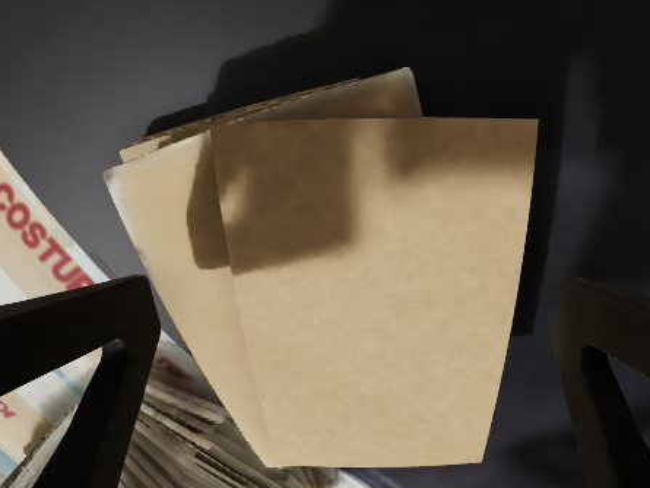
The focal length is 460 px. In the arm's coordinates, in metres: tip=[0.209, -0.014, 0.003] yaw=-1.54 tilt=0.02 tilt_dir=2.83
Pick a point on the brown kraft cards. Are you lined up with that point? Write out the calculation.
Brown kraft cards: at (393, 295)
Where the gripper would land: (354, 280)
Offset right in the image ≈ 0.009 m
Offset up in the image ≈ -0.004 m
Image right, in the arm's axes = (cos(yaw), sin(yaw)) = (cos(-1.54), sin(-1.54)) = (0.031, -1.000)
Image up, in the arm's axes = (-sin(yaw), cos(yaw)) = (1.000, 0.031)
Move = offset right * image right + offset up * image up = 0.009 * (0.031, -1.000) + (-0.004) * (1.000, 0.031) = (-0.004, -0.009) m
Target = tip + move = (0.209, -0.014) + (-0.004, -0.009) = (0.205, -0.023) m
Length of the move = sqrt((-0.004)^2 + (-0.009)^2) = 0.010 m
Lined up (within 0.02 m)? 0.010 < 0.02, so yes
